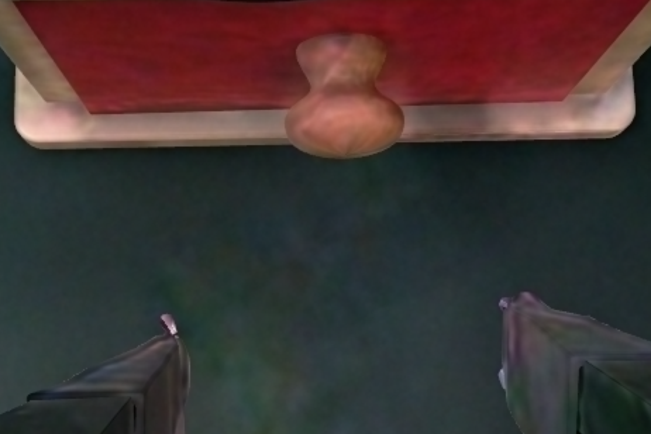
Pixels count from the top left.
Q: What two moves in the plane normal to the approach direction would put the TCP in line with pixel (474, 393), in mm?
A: right by 36 / down by 80
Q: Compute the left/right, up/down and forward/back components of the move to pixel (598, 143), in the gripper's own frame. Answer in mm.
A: right by 71 / down by 34 / forward by 122
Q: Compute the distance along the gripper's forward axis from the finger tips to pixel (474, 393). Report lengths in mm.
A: 83
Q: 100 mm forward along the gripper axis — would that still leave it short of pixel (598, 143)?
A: Yep.
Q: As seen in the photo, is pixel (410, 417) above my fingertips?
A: Nope.
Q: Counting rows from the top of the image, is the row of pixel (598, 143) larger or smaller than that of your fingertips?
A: Smaller.
